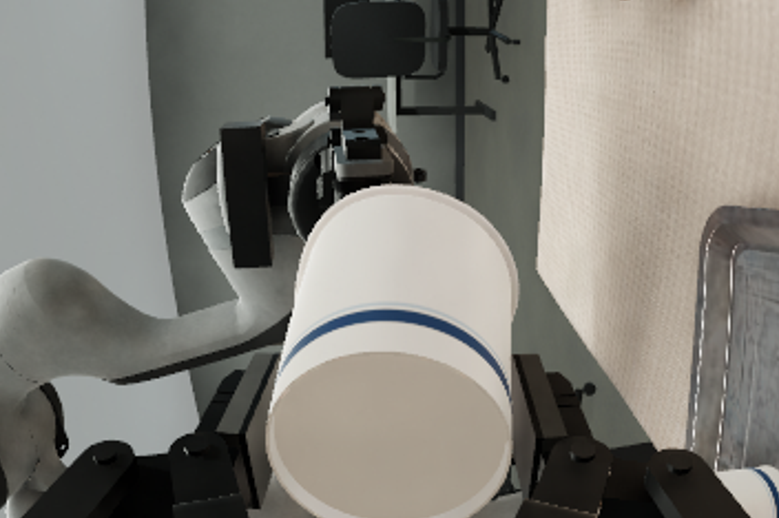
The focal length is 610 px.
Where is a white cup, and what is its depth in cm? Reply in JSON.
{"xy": [417, 337], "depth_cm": 11.8}
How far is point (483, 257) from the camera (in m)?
0.172
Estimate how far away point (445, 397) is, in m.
0.121
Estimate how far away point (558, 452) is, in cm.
10.7
